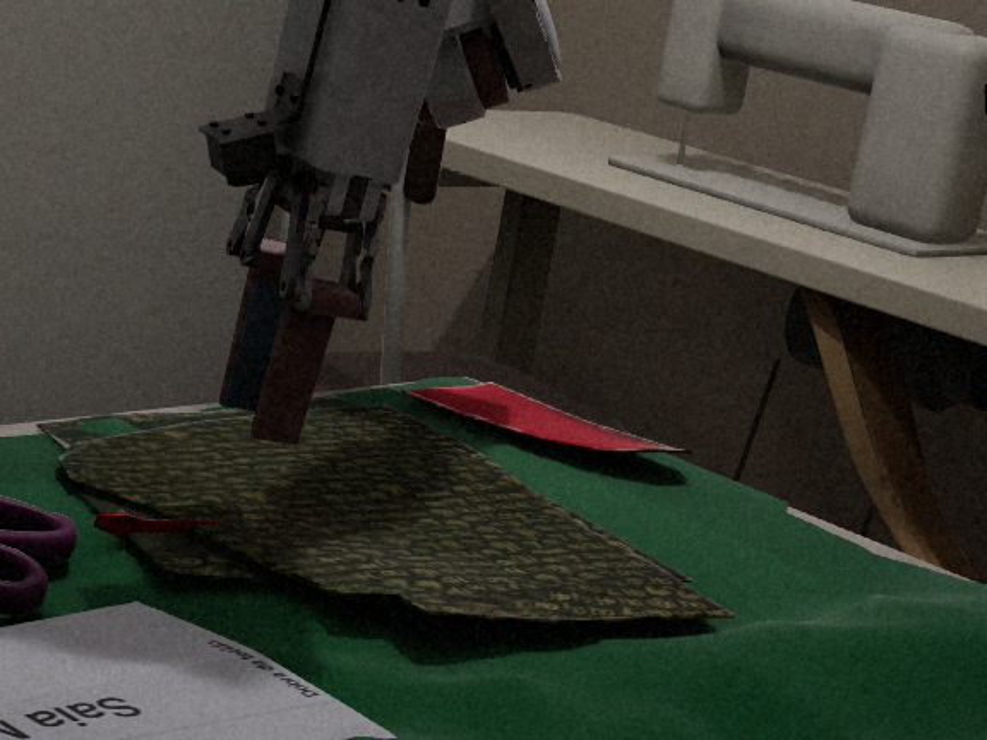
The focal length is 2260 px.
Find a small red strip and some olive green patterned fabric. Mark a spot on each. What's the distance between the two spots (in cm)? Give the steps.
Small red strip: pixel (107, 521), depth: about 95.6 cm
Olive green patterned fabric: pixel (513, 550), depth: about 101.8 cm
Gap across the image: about 17.8 cm
Depth gap = 101.8 - 95.6 = 6.2 cm
Straight-line distance = sqrt(gap across the image^2 + depth gap^2) = sqrt(17.8^2 + 6.2^2) = 18.8 cm
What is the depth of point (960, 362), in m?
2.632
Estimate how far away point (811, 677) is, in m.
0.905
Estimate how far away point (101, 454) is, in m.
1.058
